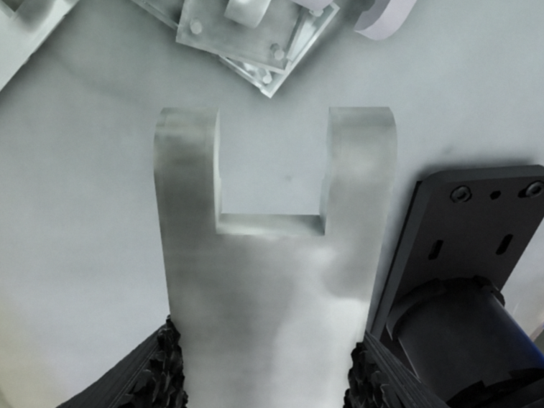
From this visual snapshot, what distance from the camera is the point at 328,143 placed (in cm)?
7.0

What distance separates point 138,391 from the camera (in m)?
0.06

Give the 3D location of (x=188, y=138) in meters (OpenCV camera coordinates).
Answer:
(-0.014, -0.011, 0.065)

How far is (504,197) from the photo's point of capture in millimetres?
201

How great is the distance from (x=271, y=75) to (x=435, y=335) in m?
0.16

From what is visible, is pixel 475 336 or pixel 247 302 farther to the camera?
pixel 475 336

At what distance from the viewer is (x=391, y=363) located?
0.239 ft

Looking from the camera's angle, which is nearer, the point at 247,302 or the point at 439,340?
the point at 247,302

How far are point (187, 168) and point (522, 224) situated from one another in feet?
0.69

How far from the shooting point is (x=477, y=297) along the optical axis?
22.2 centimetres

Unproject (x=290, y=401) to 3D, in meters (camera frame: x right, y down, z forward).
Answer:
(0.004, 0.047, 0.091)

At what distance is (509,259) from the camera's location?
0.759ft

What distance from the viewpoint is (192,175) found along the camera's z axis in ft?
0.21

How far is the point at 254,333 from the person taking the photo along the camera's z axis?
0.08 meters

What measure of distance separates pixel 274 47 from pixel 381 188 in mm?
92

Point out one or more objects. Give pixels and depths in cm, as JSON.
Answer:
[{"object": "white handle cover", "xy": [386, 18], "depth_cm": 13.5}]

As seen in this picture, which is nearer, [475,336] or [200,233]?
[200,233]

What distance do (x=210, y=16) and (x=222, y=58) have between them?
1.7cm
